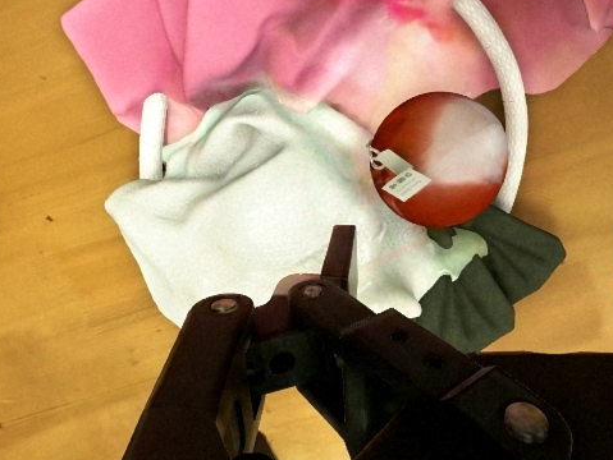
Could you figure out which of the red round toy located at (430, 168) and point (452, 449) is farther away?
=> The red round toy located at (430, 168), it's more distant.
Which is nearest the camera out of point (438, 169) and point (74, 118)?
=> point (438, 169)
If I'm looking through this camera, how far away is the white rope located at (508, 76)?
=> 0.264 metres, roughly.
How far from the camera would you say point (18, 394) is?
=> Roughly 0.431 metres from the viewpoint.
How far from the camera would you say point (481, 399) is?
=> Estimated at 0.072 metres.
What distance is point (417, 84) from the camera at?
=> It's roughly 0.286 metres from the lens.
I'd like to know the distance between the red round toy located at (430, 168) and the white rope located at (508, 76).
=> Best guess: 0.085 metres.
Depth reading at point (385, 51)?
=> Roughly 0.273 metres from the viewpoint.
